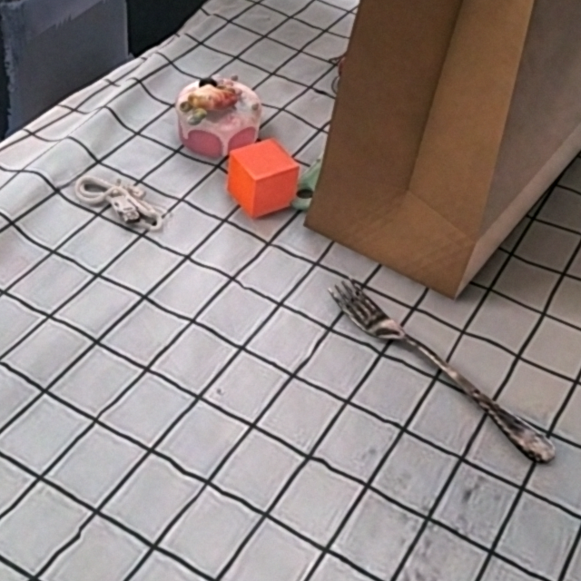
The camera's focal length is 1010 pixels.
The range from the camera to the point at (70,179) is 29.4 in.
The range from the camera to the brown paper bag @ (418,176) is 26.3 in.
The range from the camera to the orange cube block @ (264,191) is 28.5 in.
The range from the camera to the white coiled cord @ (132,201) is 28.4 in.
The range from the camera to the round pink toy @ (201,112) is 29.2 in.
